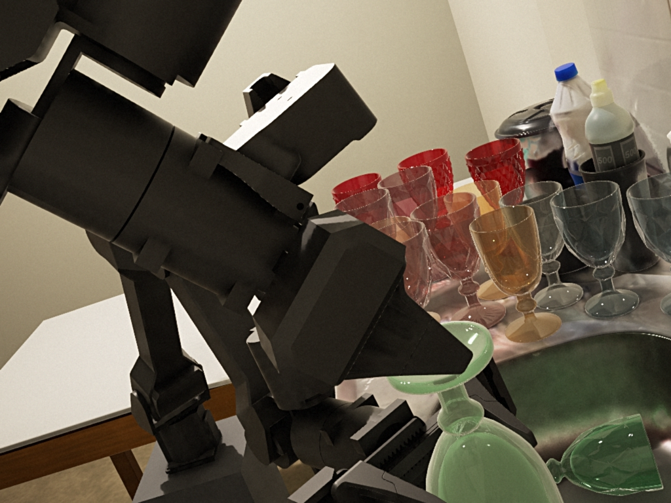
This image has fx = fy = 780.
Based on this photo, what's the distance between the green goblet at (630,452) and the blue goblet at (595,226)? Use a full sentence. Answer: The distance of the green goblet at (630,452) from the blue goblet at (595,226) is about 0.254 metres.
what's the real distance the surface at (616,132) to the detergent bottle at (602,129)
Use a full sentence. Answer: A string stretched from the surface at (616,132) to the detergent bottle at (602,129) would measure 0.017 metres.
Who's closer to the camera, the detergent bottle at (602,129) or the green goblet at (630,452)? Use a full sentence. Answer: Weighing the detergent bottle at (602,129) against the green goblet at (630,452) for camera distance, the nearer is the green goblet.
How far back from the lens is the blue goblet at (595,226)? Tell me briefly. Answer: The blue goblet at (595,226) sits 0.897 metres from the camera.
what depth is the surface at (89,216) at
Use a full sentence. Answer: The range from the camera to the surface at (89,216) is 0.312 metres.
